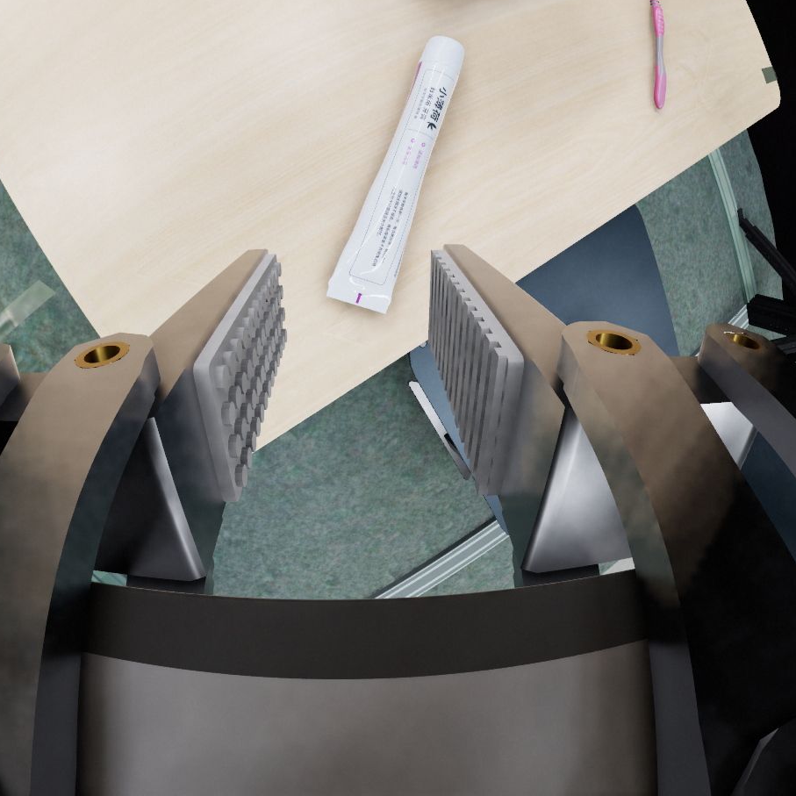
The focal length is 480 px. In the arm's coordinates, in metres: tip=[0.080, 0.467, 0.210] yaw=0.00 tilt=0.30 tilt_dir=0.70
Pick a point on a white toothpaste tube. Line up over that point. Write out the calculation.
White toothpaste tube: pixel (389, 197)
Spot straight below the gripper: (281, 255)
Offset right in the image ≈ 0.067 m
Offset up in the image ≈ 0.036 m
Image right, in the arm's axes = (cos(yaw), sin(yaw)) = (cos(0.00), sin(0.00)) = (1.000, 0.000)
Image up, in the arm's axes = (-sin(yaw), cos(yaw)) = (0.000, 1.000)
Move = offset right × image right + offset up × image up = 0.067 × (1.000, 0.000) + 0.036 × (0.000, 1.000) = (0.067, 0.036) m
Target = tip + move = (0.080, 0.467) + (0.067, 0.036) = (0.147, 0.503) m
Distance to move = √(0.067² + 0.036²) = 0.076 m
Already lined up (within 0.02 m)? 0.076 ≥ 0.02, so no
